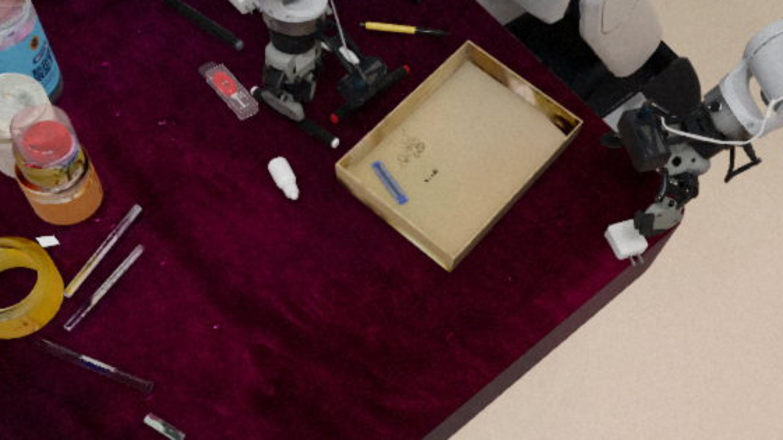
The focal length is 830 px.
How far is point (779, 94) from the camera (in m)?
0.889
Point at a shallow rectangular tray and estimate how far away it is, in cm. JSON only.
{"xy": [455, 136], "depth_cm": 120.0}
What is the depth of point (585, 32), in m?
1.407
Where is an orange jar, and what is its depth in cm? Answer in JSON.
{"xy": [62, 207], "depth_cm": 100.0}
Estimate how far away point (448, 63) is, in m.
1.224
